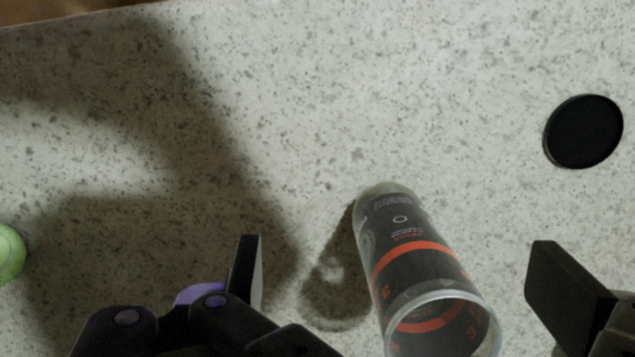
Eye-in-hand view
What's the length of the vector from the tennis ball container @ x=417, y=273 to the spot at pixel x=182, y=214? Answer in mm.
Approximately 271mm.

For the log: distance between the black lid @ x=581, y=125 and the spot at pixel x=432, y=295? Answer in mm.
Approximately 295mm.

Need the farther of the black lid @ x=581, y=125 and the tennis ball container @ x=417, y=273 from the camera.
The black lid.

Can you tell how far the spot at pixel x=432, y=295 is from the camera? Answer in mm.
Approximately 304mm.

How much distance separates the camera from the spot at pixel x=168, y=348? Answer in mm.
Approximately 105mm.

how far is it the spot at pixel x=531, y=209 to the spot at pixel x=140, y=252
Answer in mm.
Approximately 417mm.

